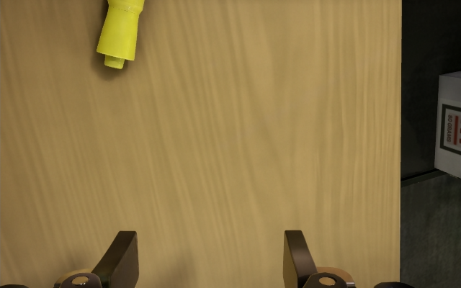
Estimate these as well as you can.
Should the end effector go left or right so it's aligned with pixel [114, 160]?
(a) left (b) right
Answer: a
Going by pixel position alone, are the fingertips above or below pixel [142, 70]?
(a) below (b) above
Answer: a
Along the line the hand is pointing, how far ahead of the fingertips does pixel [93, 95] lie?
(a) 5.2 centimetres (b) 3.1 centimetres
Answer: a
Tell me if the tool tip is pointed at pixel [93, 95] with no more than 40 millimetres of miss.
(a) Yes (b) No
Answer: b
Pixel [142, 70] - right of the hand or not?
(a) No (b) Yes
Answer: a
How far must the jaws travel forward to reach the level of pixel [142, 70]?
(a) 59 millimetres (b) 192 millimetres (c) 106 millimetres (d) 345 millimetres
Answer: a
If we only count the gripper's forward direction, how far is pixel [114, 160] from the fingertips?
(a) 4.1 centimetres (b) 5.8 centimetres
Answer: b
